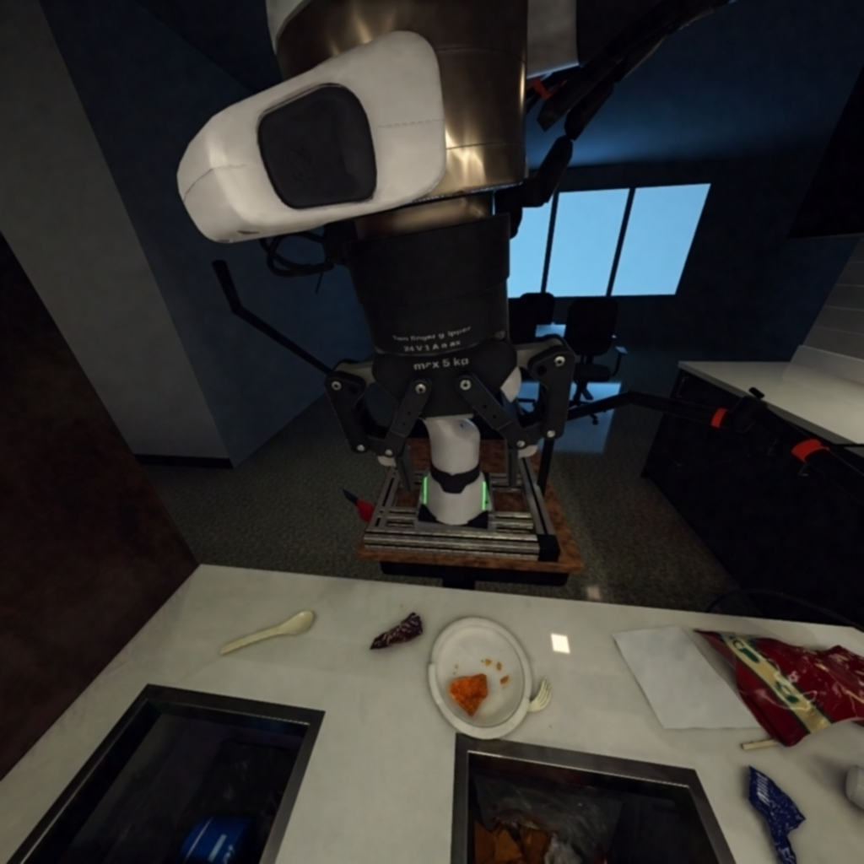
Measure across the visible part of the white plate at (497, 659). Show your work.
True size ~ 14.9 cm
Opposite edges: (435, 700), (525, 655)
Size in the image = sqrt((525 - 435)**2 + (700 - 655)**2) = 101 px
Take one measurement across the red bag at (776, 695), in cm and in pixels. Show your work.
True size ~ 13.0 cm
Opposite edges: (772, 736), (782, 642)
Size in the image = sqrt((782 - 772)**2 + (736 - 642)**2) = 95 px
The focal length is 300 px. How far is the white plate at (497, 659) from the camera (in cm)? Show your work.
Distance = focal length * true size / size in the image = 300 * 14.9 / 101 = 44.3 cm
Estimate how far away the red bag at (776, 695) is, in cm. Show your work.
Distance = focal length * true size / size in the image = 300 * 13.0 / 95 = 41.1 cm
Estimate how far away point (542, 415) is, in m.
0.193
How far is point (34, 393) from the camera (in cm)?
39.0
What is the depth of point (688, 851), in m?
0.483
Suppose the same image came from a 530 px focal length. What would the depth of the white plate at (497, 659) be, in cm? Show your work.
Distance = focal length * true size / size in the image = 530 * 14.9 / 101 = 78.2 cm
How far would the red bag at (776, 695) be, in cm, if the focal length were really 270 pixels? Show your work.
Distance = focal length * true size / size in the image = 270 * 13.0 / 95 = 36.9 cm
